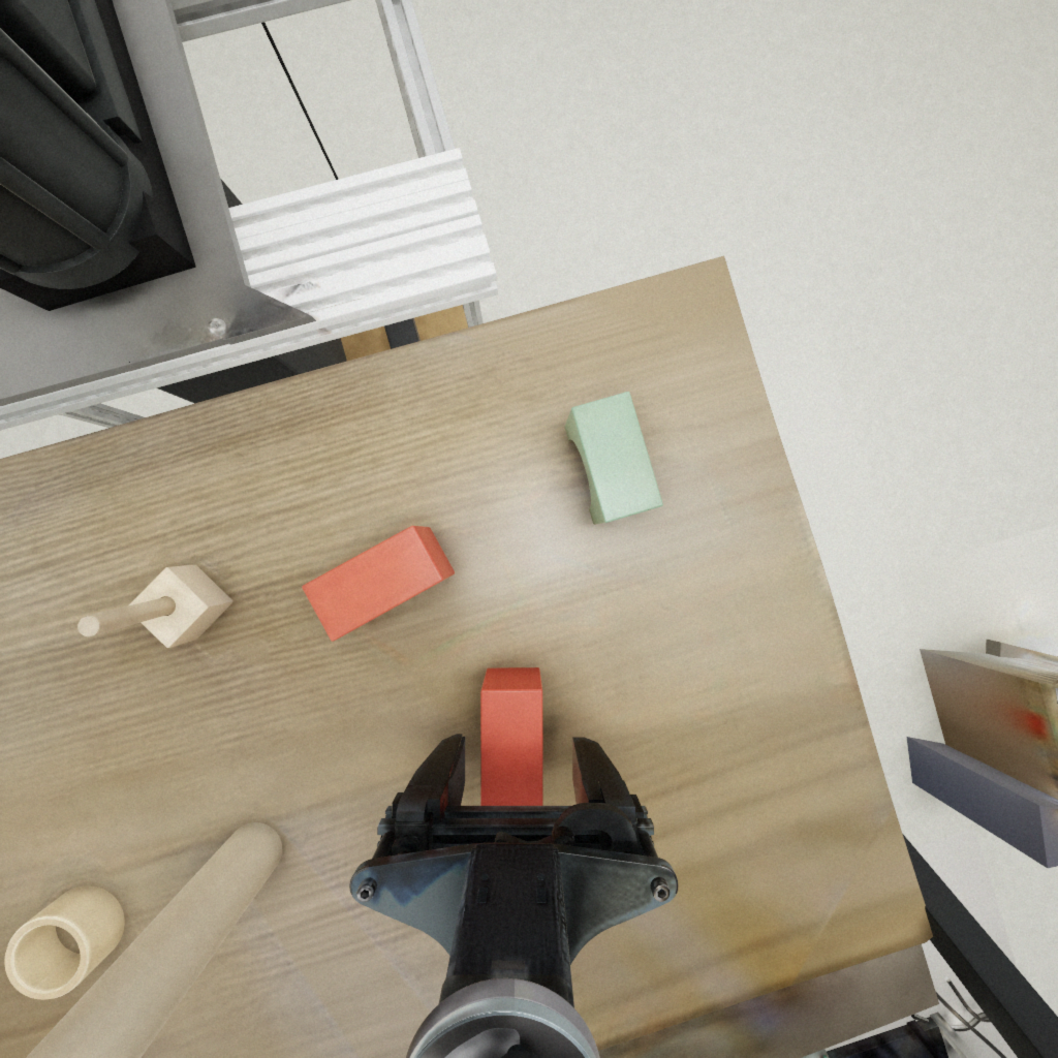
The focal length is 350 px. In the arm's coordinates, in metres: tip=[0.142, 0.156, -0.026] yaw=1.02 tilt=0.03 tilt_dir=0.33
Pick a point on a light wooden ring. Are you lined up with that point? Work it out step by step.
Light wooden ring: pixel (57, 971)
Where the gripper would land: (519, 748)
Offset right in the image ≈ -0.240 m
Offset up in the image ≈ -0.119 m
Image right, in the arm's axes = (cos(yaw), sin(yaw)) = (cos(1.02), sin(1.02)) = (0.523, 0.852)
Image up, in the arm's axes = (-sin(yaw), cos(yaw)) = (-0.852, 0.523)
Move = offset right × image right + offset up × image up = -0.240 × (0.523, 0.852) + (-0.119) × (-0.852, 0.523) = (-0.024, -0.267) m
Goal = tip + move = (0.142, 0.156) + (-0.024, -0.267) = (0.118, -0.111) m
Distance to move = √((-0.024)² + (-0.267)²) = 0.268 m
Lined up (within 0.02 m)? 0.268 ≥ 0.02, so no
